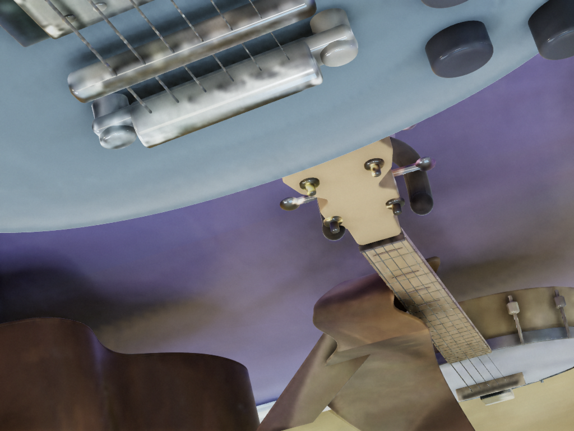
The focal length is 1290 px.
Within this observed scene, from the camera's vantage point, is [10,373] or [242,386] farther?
[242,386]

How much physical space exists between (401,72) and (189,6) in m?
0.113

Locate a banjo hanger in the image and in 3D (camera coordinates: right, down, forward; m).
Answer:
(420, 201), at (0.089, -0.009, 0.854)

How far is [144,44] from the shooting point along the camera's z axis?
412mm

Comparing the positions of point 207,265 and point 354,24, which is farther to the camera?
point 207,265

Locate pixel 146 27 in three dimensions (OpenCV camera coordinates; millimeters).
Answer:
(-46, -61, 416)

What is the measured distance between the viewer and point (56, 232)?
1039mm

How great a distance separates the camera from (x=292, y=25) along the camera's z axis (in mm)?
440

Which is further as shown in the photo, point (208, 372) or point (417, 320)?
point (208, 372)

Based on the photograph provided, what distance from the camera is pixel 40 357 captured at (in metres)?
1.034

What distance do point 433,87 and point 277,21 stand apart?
13.3 centimetres

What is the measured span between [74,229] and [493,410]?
1022mm

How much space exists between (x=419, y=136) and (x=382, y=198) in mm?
195

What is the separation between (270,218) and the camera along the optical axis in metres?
1.131

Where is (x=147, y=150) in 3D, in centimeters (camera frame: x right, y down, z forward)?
(-5.4, -2.5, 49.7)

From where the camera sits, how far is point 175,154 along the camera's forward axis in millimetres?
506

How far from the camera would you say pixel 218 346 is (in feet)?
5.008

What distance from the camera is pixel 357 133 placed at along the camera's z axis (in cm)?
55.0
